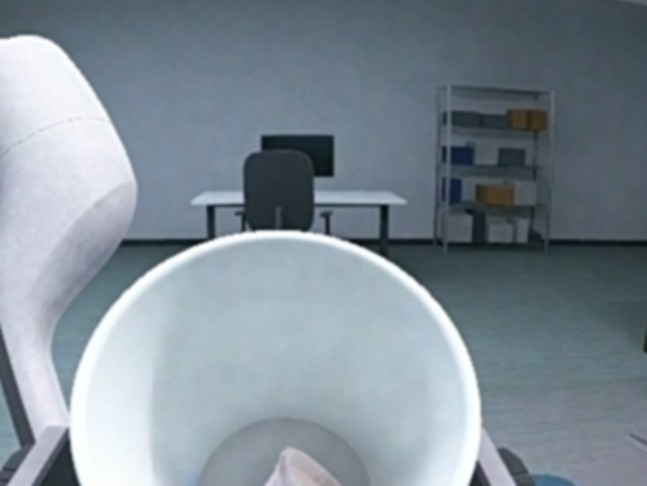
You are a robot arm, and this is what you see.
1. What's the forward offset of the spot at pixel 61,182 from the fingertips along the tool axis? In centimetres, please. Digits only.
24.9
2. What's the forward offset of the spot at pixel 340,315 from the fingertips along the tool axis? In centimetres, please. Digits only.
0.8
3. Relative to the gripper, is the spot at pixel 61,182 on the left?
Yes
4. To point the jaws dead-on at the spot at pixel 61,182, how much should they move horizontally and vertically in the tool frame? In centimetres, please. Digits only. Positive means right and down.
(-14.3, -3.3)
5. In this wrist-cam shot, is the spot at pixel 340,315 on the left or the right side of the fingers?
right
